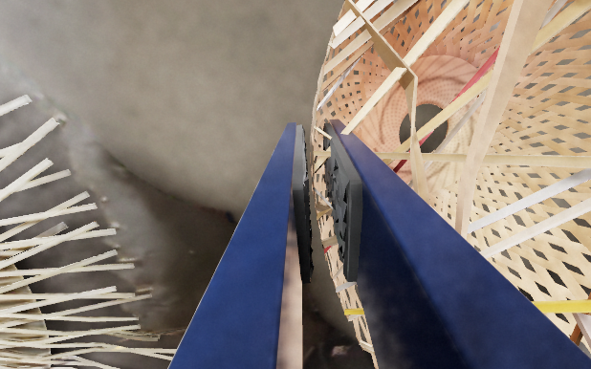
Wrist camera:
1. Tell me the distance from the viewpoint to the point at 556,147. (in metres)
That's 0.153 metres.
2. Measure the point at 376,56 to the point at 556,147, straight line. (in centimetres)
Looks like 14.0 centimetres.
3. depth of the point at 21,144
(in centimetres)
It's roughly 15.9 centimetres from the lens.
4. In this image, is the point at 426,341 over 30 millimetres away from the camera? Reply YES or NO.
NO.
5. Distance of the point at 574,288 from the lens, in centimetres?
Depth: 13.5 centimetres.
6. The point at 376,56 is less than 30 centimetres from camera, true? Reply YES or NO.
YES.
